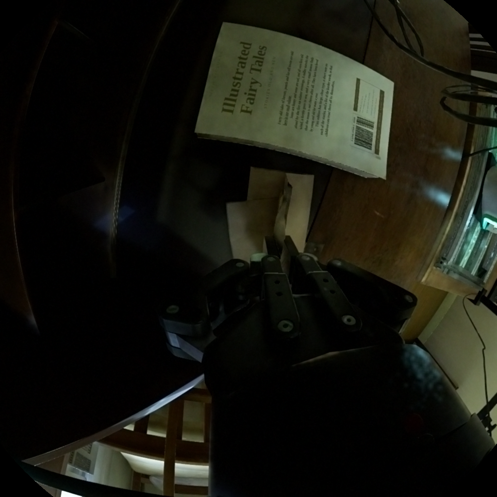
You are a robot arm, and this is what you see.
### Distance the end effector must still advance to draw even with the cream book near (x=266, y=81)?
5.3 cm.

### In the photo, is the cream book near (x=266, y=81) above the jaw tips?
Yes.

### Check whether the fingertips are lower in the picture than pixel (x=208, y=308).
No.

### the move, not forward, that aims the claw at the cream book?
0.3 cm left, 14.4 cm up.

